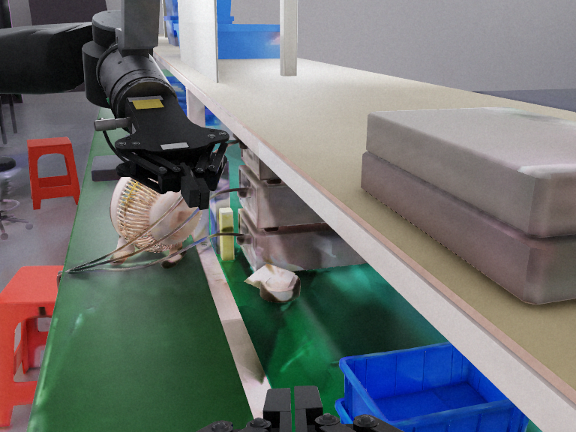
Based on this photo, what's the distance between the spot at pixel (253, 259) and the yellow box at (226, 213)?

Approx. 122 mm

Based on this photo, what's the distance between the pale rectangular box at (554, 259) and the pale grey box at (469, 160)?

Approx. 68 mm

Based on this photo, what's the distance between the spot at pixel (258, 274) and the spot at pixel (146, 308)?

Approx. 234 mm

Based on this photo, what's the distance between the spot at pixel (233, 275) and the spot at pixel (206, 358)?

Approx. 324 mm

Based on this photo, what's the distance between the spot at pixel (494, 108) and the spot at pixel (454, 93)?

Approx. 638 mm

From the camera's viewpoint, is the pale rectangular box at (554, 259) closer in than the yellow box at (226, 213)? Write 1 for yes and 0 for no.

1

